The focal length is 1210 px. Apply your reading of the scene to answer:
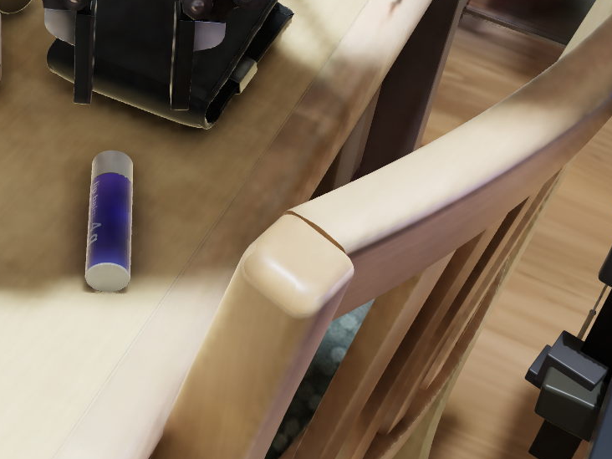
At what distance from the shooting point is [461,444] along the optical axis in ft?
4.678

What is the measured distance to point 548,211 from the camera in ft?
5.688

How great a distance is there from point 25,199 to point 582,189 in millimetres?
1363

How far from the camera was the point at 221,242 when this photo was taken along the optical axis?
20.62 inches

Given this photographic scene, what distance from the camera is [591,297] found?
1628mm

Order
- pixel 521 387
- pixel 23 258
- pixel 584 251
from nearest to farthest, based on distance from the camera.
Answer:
1. pixel 23 258
2. pixel 521 387
3. pixel 584 251

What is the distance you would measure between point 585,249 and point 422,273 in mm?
1245

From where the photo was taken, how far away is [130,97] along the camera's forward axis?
559 millimetres

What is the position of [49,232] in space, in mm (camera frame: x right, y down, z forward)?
(-109, 1, 512)

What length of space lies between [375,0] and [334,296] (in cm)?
31.7

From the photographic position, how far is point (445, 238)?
45.3 centimetres

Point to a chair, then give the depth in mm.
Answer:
(357,371), 555 mm

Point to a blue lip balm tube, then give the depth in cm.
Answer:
[109,252], 48.5 cm

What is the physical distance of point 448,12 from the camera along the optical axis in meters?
1.082

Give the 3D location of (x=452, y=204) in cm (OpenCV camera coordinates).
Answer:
(5.1, -0.9, 42.4)

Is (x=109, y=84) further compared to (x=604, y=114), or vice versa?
(x=109, y=84)

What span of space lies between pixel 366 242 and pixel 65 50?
8.90 inches

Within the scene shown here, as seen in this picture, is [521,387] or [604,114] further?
[521,387]

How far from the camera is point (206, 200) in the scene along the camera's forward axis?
1.772 feet
